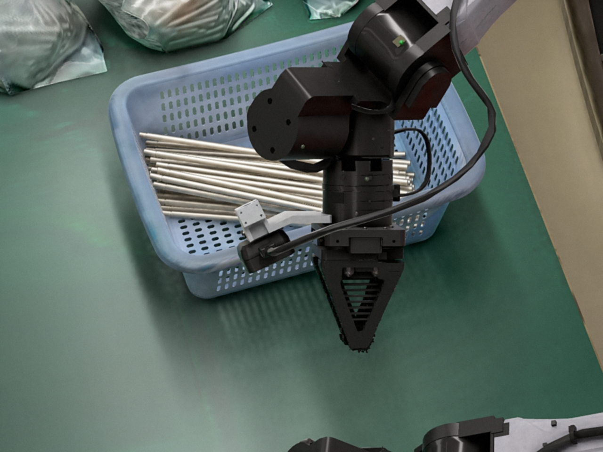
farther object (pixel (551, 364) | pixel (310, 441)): pixel (551, 364)
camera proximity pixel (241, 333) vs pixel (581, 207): pixel (241, 333)
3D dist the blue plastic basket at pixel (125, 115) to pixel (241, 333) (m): 0.23
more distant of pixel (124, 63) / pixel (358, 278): pixel (124, 63)
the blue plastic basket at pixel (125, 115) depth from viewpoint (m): 2.05
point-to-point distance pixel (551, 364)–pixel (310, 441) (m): 0.42
